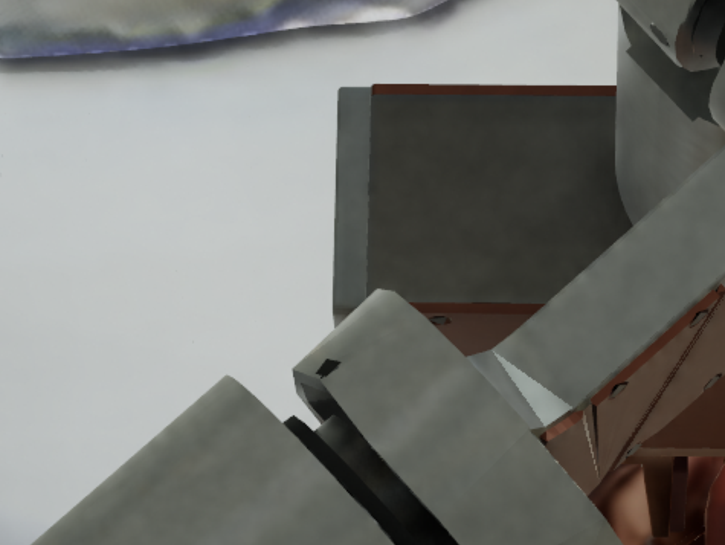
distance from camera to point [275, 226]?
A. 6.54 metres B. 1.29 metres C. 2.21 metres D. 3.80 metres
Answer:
B.
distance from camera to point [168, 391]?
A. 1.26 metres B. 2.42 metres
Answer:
A.
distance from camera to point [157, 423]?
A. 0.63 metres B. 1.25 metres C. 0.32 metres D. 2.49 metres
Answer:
B.
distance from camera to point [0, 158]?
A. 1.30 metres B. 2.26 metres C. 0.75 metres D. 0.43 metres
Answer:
A.
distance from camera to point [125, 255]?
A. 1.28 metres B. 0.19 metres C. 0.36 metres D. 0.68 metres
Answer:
A.
